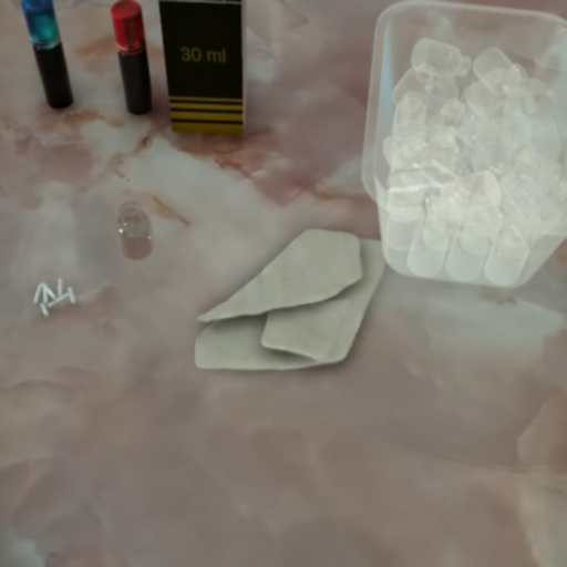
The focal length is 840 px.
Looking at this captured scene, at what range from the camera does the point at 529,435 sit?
43.7cm

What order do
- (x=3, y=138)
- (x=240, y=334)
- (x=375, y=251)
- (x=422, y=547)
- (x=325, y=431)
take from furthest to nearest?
(x=3, y=138), (x=375, y=251), (x=240, y=334), (x=325, y=431), (x=422, y=547)

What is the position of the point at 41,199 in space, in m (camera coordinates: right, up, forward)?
(-0.150, 0.052, 0.522)

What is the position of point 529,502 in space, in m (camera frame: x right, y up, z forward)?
(0.122, -0.108, 0.415)

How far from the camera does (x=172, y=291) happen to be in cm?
48.4

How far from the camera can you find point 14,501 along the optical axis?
0.408 meters

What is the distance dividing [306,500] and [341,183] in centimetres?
21.3

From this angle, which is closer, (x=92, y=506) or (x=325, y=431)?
(x=92, y=506)

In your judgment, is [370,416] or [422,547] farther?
[370,416]

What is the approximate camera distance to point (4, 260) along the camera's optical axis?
0.494 metres

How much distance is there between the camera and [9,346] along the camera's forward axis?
460 mm

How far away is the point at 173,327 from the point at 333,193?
0.139 metres

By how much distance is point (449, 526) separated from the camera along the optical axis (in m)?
0.407

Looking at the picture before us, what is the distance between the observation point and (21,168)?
537 millimetres

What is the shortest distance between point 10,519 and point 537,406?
0.273 m

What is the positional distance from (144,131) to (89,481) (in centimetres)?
24.6

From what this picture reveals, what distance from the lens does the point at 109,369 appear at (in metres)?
0.453
